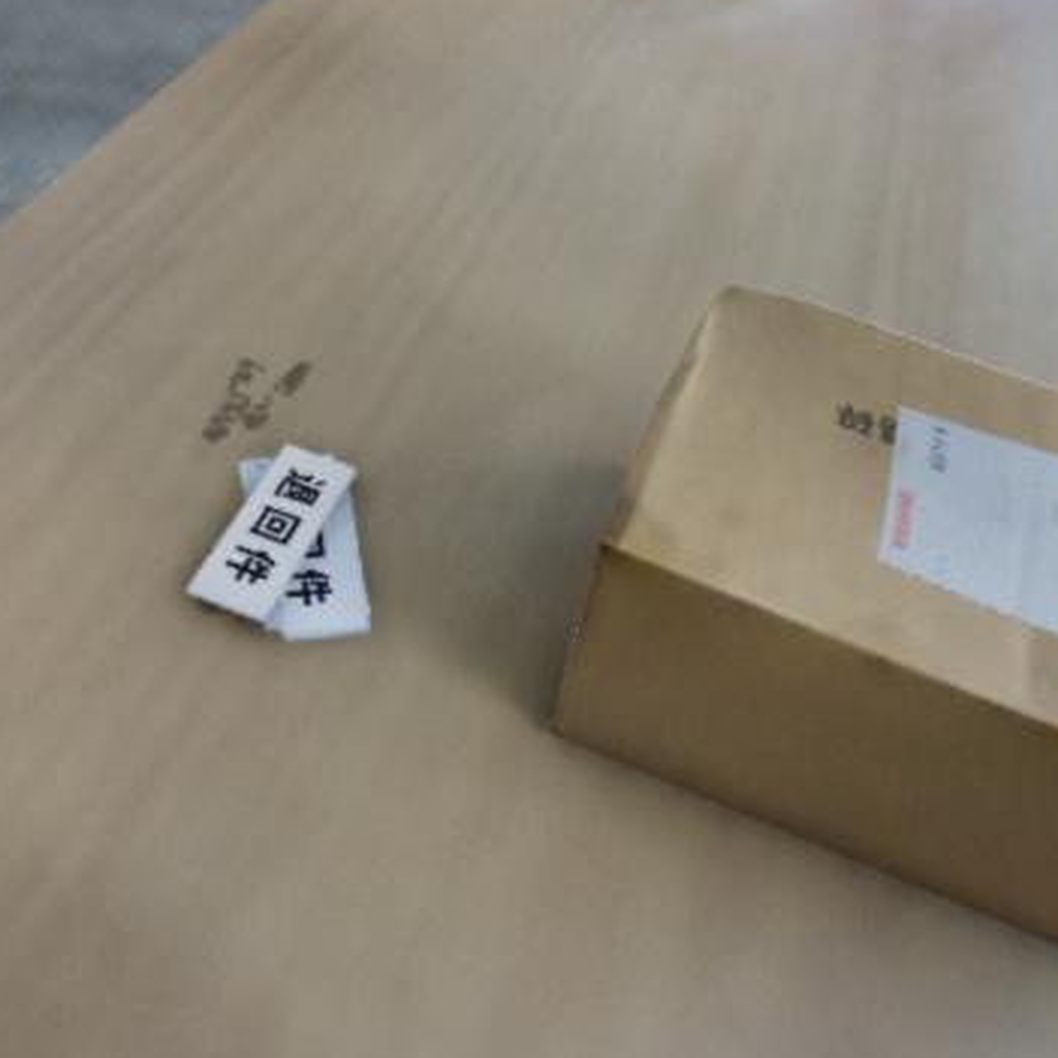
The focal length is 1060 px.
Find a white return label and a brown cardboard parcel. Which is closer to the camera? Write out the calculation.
White return label: at (266, 516), depth ≈ 39.5 cm
Brown cardboard parcel: at (845, 631), depth ≈ 27.6 cm
Comparison: 27.6 < 39.5
Closer: brown cardboard parcel
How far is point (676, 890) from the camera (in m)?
0.330
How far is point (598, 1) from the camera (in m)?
0.731
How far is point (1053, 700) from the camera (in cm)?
26.9
